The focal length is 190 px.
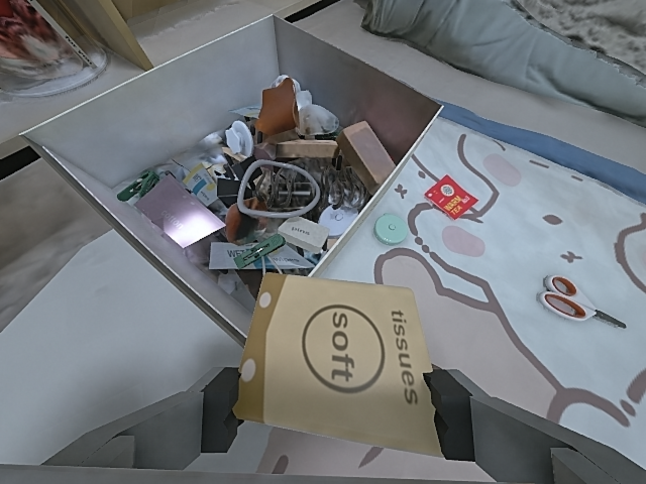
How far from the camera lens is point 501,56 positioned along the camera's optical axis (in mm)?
446

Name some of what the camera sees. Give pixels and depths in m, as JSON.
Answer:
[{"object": "brown block", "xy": [372, 154], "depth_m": 0.233}, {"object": "orange brown curved sheet", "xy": [274, 112], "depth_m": 0.251}, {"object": "grey white storage box", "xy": [183, 107], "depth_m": 0.244}, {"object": "light grey ring", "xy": [302, 171], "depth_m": 0.230}, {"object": "yellow pocket tissue pack", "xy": [294, 360], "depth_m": 0.072}]

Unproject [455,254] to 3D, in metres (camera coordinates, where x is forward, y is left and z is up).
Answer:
(0.280, -0.197, -0.019)

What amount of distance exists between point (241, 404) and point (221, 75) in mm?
361

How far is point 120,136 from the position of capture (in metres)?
0.211

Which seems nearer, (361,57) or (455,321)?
(455,321)

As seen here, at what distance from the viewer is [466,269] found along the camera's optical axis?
0.886ft

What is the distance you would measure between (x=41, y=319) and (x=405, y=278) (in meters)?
0.437

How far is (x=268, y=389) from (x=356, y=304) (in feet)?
0.150

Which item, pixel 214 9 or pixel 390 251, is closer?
pixel 390 251

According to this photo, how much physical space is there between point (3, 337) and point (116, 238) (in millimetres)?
139

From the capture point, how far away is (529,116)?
407 mm

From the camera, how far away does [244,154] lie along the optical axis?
0.875 feet

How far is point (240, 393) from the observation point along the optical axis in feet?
0.218

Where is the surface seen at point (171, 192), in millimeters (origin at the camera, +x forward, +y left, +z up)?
(212, 171, 56)

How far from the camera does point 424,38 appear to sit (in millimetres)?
491

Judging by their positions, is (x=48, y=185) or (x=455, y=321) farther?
(x=48, y=185)

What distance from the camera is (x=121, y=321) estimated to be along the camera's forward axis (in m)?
0.217
